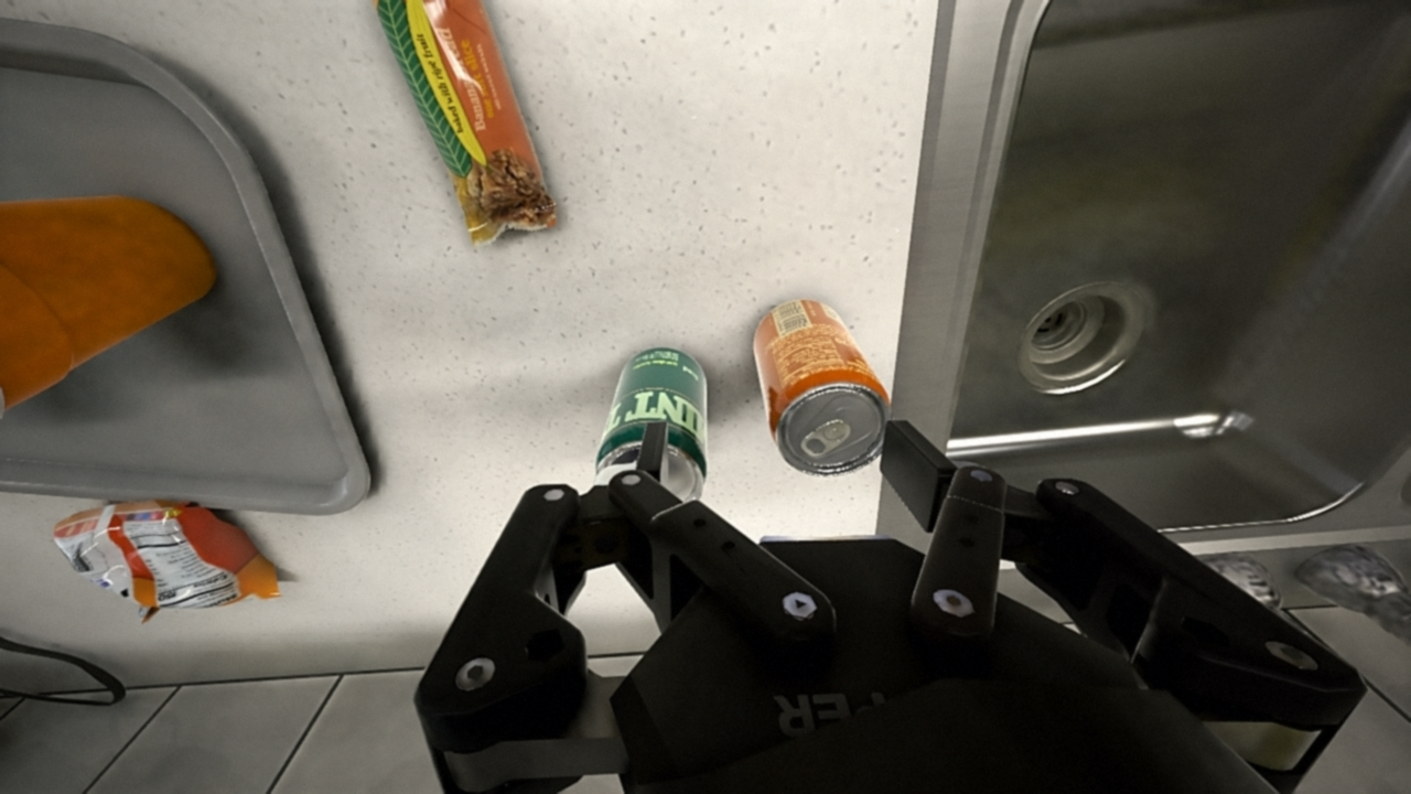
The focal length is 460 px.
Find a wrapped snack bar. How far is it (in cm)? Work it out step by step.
Pixel: (481, 170)
Edge pixels: (426, 126), (513, 93)
Size in pixels = √((513 - 426)² + (126 - 93)²) = 93 px
True size ≈ 4.3 cm
Distance = focal length · true size / size in pixels = 460 · 4.3 / 93 = 21.3 cm
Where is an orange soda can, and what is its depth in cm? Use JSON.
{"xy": [836, 383], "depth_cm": 19.8}
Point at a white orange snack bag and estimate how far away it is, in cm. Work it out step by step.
Pixel: (191, 543)
Edge pixels: (155, 499), (176, 608)
Size in pixels = √((176 - 155)² + (608 - 499)²) = 111 px
True size ≈ 8.9 cm
Distance = focal length · true size / size in pixels = 460 · 8.9 / 111 = 36.9 cm
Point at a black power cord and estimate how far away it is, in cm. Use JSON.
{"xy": [116, 693], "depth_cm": 50.8}
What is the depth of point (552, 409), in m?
0.330
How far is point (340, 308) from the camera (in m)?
0.288
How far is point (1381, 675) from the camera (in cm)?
40.8
